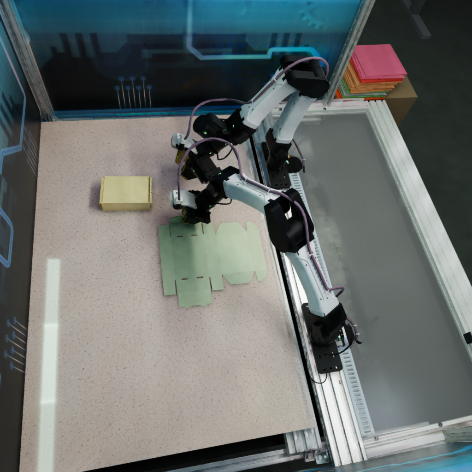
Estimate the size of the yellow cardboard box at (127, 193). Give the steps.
True size ≈ 15.6 cm
Opposite edges: (100, 193), (151, 193)
Size in the image = 151 − 100 = 51 px
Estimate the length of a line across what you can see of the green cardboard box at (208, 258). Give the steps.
True size ≈ 31.6 cm
Opposite edges: (161, 264), (263, 253)
Size in the image = √((263 − 161)² + (264 − 253)²) = 103 px
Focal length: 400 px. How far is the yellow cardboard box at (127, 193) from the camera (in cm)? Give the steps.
Depth = focal length × true size ÷ size in the image = 400 × 15.6 ÷ 51 = 122.4 cm
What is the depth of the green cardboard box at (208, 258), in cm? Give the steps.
Depth = focal length × true size ÷ size in the image = 400 × 31.6 ÷ 103 = 122.7 cm
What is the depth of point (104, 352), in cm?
107.0
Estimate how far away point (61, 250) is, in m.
1.192
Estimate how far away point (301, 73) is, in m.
1.050
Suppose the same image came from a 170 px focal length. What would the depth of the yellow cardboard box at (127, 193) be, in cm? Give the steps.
Depth = focal length × true size ÷ size in the image = 170 × 15.6 ÷ 51 = 52.0 cm
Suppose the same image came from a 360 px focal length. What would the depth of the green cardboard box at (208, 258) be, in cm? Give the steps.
Depth = focal length × true size ÷ size in the image = 360 × 31.6 ÷ 103 = 110.4 cm
